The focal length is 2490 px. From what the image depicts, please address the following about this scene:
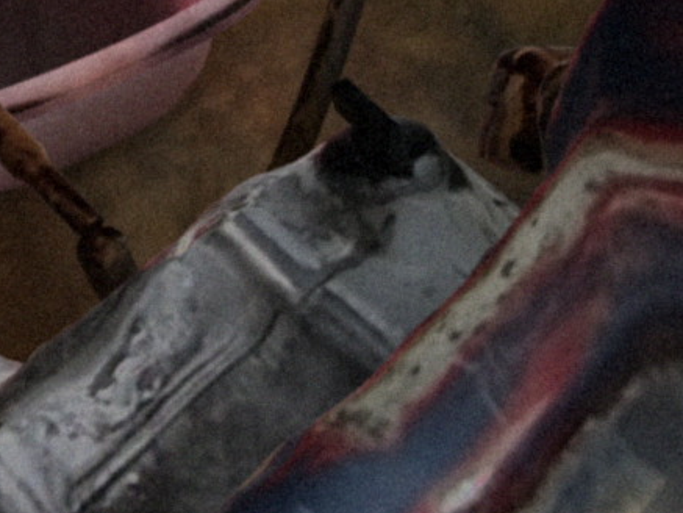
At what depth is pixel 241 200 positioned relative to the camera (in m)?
0.610

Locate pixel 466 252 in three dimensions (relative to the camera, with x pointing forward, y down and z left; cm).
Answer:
(60.7, -0.1, -3.0)

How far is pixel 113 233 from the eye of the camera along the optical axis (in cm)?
74.7

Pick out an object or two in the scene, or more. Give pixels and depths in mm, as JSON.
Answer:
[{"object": "black oil filler cap", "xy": [405, 143], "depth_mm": 600}, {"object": "kick start lever", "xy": [303, 139], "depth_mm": 721}]

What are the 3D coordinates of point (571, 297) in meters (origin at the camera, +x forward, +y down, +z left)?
(0.470, 0.008, -0.043)

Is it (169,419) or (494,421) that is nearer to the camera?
(494,421)

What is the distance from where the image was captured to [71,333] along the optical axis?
60.0 cm

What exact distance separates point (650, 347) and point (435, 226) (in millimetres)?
150

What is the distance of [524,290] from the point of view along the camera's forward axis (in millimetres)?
476

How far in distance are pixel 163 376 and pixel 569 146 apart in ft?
0.406

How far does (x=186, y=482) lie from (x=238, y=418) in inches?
0.76

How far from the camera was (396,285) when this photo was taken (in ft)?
1.954

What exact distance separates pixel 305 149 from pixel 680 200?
26.5 centimetres

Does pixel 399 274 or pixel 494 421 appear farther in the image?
pixel 399 274

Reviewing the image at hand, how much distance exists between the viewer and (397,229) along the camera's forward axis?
1.970 feet

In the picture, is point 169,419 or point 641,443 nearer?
point 641,443

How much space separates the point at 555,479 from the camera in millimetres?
457

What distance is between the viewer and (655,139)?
18.90 inches
